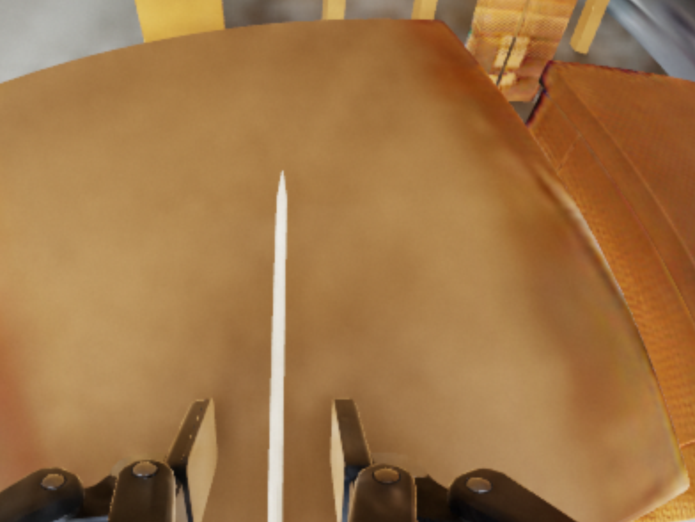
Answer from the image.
Operator: Is the camera more than 0.05 m away from point (4, 474)? Answer yes or no.
Robot: yes
Operator: Along the viewing direction, how far away is the thin wooden skewer at (279, 359)? Reply in plain English.
Robot: I'd estimate 0.14 m.
Operator: Of point (378, 338) and point (133, 474), which is a longer way from the camera? Reply in plain English.
Robot: It would be point (378, 338).
Operator: camera to point (50, 419) distance pls
Reply in plain English.
Robot: About 0.12 m from the camera.
